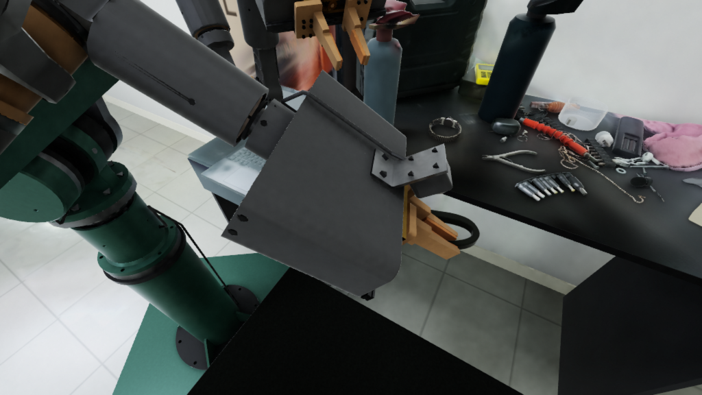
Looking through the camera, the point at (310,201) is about 0.13 meters away.
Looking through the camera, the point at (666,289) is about 0.67 meters away.
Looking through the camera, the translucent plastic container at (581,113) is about 0.62 meters away.
